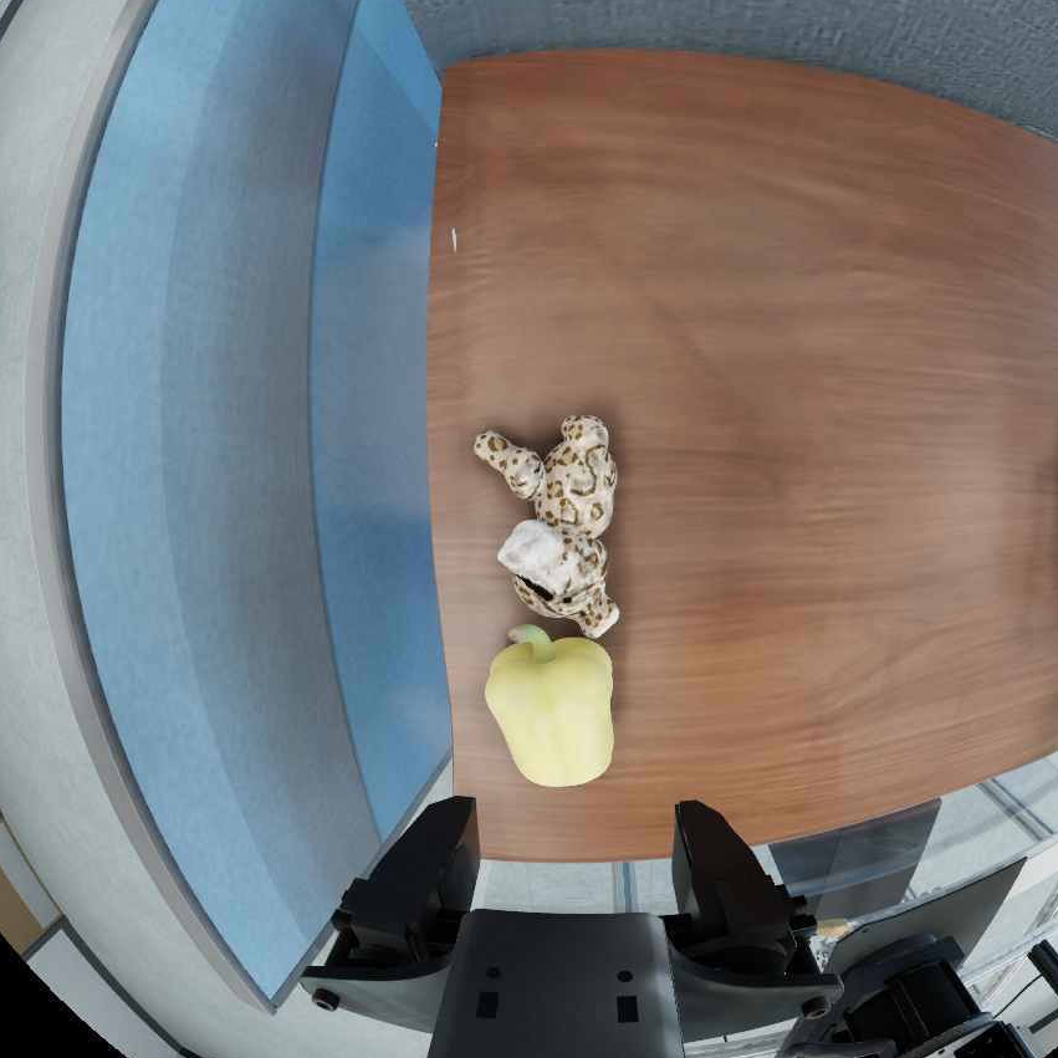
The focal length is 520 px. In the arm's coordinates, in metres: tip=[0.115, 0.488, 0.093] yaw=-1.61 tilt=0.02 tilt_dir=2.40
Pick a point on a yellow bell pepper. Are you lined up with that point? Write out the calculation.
Yellow bell pepper: pixel (530, 679)
Going straight down, the gripper lands at: (578, 738)
Gap right in the image ≈ -0.016 m
Gap up in the image ≈ 0.022 m
Image right, in the arm's axes = (cos(yaw), sin(yaw)) = (cos(-1.61), sin(-1.61)) = (-0.039, -0.999)
Image up, in the arm's axes = (-sin(yaw), cos(yaw)) = (0.999, -0.039)
Move = gap right × image right + gap up × image up = -0.016 × (-0.039, -0.999) + 0.022 × (0.999, -0.039) = (0.023, 0.015) m
New position = tip + move = (0.115, 0.488) + (0.023, 0.015) = (0.138, 0.503) m
Distance to move = √(0.023² + 0.015²) = 0.027 m
Lined up (within 0.02 m)? 0.027 ≥ 0.02, so no
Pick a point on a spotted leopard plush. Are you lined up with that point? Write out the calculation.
Spotted leopard plush: pixel (546, 558)
Going straight down, the gripper lands at: (578, 738)
Gap right in the image ≈ -0.011 m
Gap up in the image ≈ 0.064 m
Image right, in the arm's axes = (cos(yaw), sin(yaw)) = (cos(-1.61), sin(-1.61)) = (-0.039, -0.999)
Image up, in the arm's axes = (-sin(yaw), cos(yaw)) = (0.999, -0.039)
Move = gap right × image right + gap up × image up = -0.011 × (-0.039, -0.999) + 0.064 × (0.999, -0.039) = (0.064, 0.008) m
New position = tip + move = (0.115, 0.488) + (0.064, 0.008) = (0.179, 0.496) m
Distance to move = √(0.064² + 0.008²) = 0.064 m
Lined up (within 0.02 m)? 0.064 ≥ 0.02, so no
